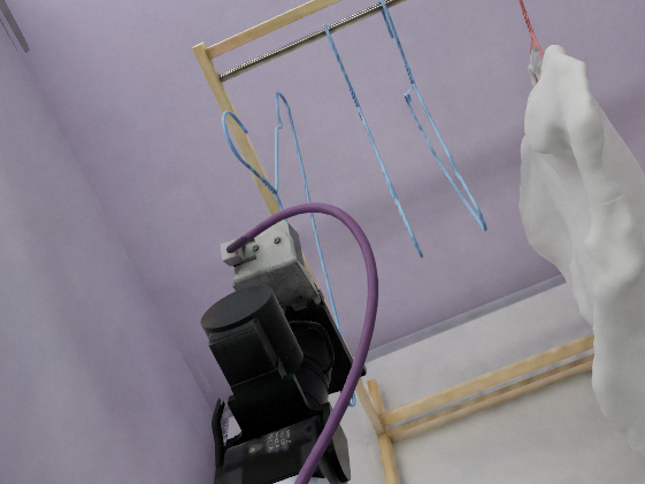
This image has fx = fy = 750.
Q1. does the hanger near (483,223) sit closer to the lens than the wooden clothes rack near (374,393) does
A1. Yep

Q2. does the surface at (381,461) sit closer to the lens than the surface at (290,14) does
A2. Nope

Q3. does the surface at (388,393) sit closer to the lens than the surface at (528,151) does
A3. Nope

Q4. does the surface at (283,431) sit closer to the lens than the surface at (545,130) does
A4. Yep

